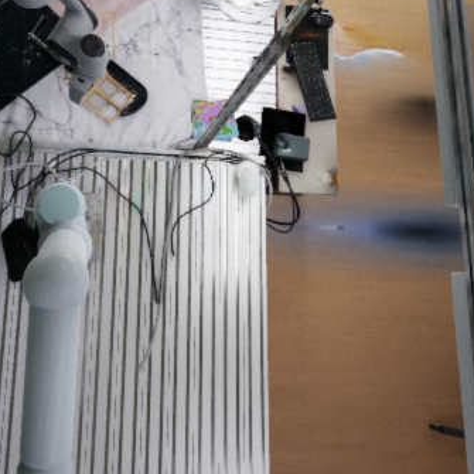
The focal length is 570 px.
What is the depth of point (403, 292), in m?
2.858
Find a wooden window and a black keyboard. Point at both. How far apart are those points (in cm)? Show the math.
Wooden window: pixel (96, 98), depth ~ 198.9 cm
Black keyboard: pixel (313, 95), depth ~ 214.5 cm
Gap across the image ~ 78.6 cm
Depth gap = 214.5 - 198.9 = 15.6 cm
Straight-line distance = sqrt(gap across the image**2 + depth gap**2) = sqrt(78.6**2 + 15.6**2) = 80.1 cm
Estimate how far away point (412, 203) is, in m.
2.980
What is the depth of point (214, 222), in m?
1.917
